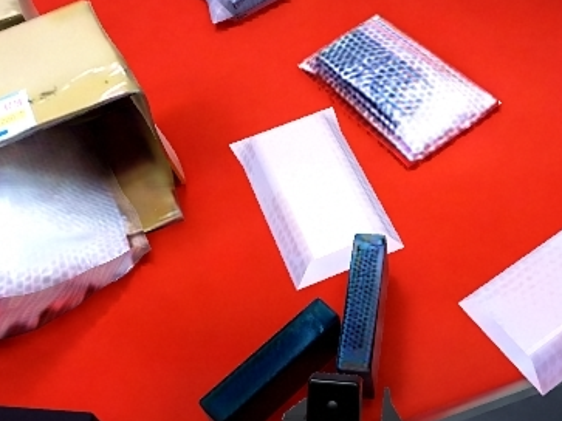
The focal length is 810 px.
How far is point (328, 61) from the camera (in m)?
1.066
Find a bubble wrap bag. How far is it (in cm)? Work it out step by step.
Location: (319, 208)
Opposite edges: (266, 219), (363, 173)
Apparent span = sqrt((363 - 266)**2 + (219 - 173)**2) = 107 px
Physical span ~ 12.7 cm
Depth = focal length * physical span / apparent span = 810 * 12.7 / 107 = 96.1 cm
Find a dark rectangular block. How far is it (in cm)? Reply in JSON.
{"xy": [248, 406], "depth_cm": 76.4}
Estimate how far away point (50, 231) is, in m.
0.865
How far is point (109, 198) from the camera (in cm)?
96.7
